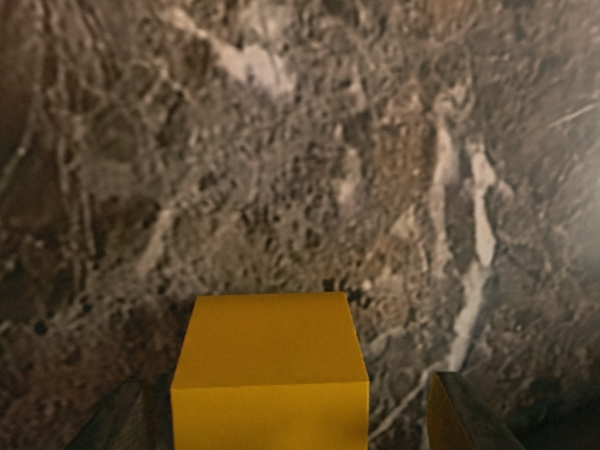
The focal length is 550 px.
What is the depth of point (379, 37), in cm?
10.7
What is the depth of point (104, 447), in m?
0.078
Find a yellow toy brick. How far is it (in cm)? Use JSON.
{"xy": [303, 447], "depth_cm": 9.0}
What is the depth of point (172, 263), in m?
0.115
